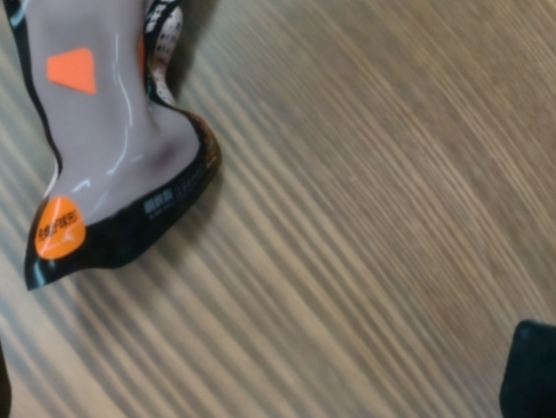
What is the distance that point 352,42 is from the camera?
19.0 cm

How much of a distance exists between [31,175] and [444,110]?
0.14 metres

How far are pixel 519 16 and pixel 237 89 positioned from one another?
0.369ft

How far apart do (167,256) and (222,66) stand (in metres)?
0.07

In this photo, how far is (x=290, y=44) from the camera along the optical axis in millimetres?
189

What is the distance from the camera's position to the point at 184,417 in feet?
0.58

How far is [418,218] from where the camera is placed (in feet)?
0.62

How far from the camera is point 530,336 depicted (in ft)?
0.24

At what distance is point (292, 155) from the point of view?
186 millimetres

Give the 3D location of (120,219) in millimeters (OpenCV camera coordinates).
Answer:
(-44, 3, 153)

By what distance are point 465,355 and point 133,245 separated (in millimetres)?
119

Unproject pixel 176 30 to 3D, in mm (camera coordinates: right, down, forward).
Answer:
(-31, -57, 170)

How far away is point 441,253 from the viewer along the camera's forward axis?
188 millimetres

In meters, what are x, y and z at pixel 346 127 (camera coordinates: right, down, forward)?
(0.023, -0.028, 0.188)

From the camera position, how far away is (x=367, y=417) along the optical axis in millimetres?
183

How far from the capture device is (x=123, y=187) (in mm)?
149
